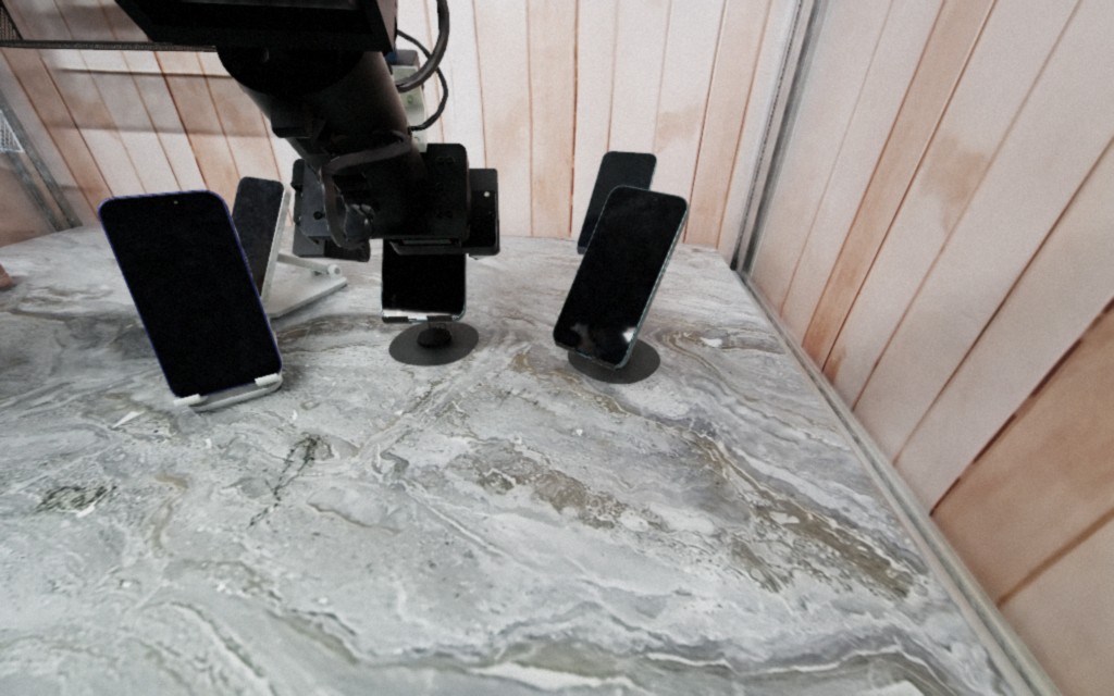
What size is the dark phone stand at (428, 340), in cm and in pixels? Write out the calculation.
True span ≈ 8.5 cm
Opposite edges: (393, 340), (478, 340)
Span in pixels = 478 - 393 = 85 px
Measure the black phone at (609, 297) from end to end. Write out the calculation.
True span ≈ 14.6 cm
Opposite edges: (585, 356), (654, 191)
Span in pixels = sqrt((654 - 585)^2 + (356 - 191)^2) = 179 px
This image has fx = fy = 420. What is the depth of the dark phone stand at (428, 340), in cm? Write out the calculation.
Distance = focal length * true span / span in pixels = 420 * 8.5 / 85 = 42.0 cm
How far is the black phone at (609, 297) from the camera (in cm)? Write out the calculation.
Distance = focal length * true span / span in pixels = 420 * 14.6 / 179 = 34.3 cm
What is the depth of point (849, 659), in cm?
19.2
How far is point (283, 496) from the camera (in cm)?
26.2
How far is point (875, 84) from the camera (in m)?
0.414
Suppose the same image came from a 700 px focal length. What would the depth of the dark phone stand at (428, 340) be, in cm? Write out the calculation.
Distance = focal length * true span / span in pixels = 700 * 8.5 / 85 = 70.0 cm
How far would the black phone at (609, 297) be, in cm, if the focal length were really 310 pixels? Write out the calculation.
Distance = focal length * true span / span in pixels = 310 * 14.6 / 179 = 25.3 cm
